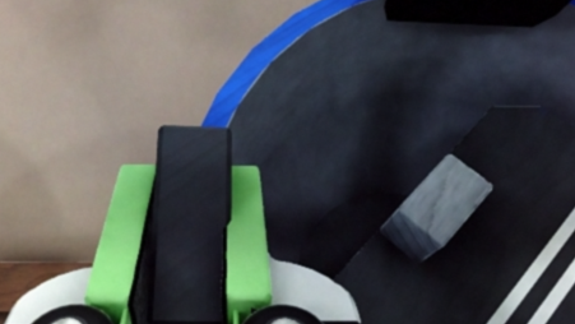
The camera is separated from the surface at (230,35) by 12 in.
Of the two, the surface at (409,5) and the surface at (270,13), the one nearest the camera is the surface at (409,5).
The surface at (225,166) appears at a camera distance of 3 in.
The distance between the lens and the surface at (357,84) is 7 in.
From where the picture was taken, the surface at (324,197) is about 7 in away.
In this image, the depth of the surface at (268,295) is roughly 3 in.
